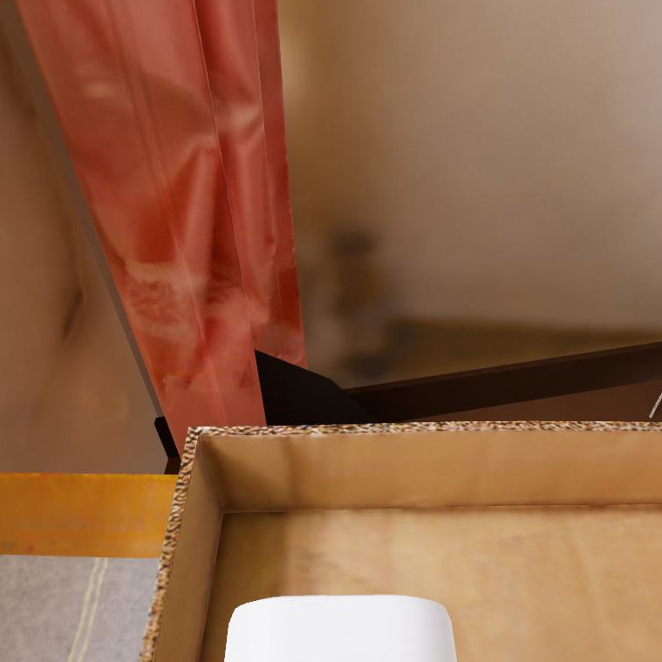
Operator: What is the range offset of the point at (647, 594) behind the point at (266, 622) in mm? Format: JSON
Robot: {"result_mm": 146}
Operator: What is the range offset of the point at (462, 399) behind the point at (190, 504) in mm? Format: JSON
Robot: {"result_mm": 790}
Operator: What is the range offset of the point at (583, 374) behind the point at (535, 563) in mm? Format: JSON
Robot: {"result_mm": 772}
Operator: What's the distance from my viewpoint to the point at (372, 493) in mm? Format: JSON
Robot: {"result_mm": 261}
